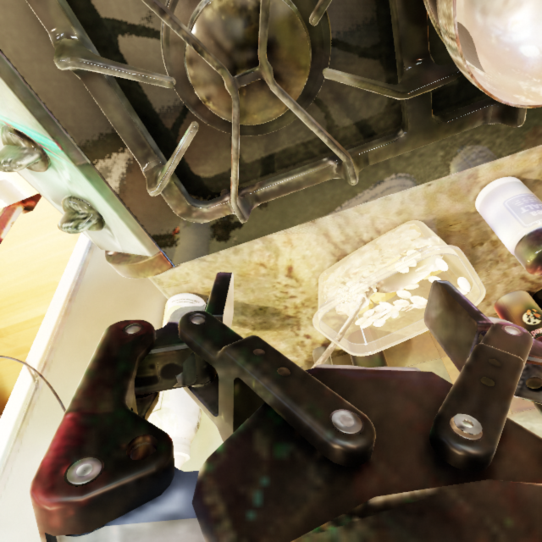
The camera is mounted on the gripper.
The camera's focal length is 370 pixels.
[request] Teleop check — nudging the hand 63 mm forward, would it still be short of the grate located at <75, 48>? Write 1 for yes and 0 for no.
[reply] 1
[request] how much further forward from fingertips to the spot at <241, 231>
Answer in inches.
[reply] 9.0
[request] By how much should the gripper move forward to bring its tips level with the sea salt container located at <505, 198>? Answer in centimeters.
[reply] 20.1
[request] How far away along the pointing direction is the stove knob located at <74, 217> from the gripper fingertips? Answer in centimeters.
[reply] 21.4
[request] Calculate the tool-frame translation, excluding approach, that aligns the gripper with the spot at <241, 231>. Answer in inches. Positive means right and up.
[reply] -2.2, -1.7
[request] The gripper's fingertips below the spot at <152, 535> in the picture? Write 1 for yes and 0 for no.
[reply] 0
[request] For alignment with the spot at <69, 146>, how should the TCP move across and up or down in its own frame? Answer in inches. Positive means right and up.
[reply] -7.8, 1.9
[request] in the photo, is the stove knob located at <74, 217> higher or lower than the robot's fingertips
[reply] higher
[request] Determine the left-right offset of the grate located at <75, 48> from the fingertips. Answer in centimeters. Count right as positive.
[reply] -14.9
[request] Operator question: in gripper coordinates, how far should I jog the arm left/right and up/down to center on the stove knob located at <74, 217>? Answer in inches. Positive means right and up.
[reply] -8.9, -0.9
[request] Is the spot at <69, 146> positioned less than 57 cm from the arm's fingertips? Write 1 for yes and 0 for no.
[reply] 1
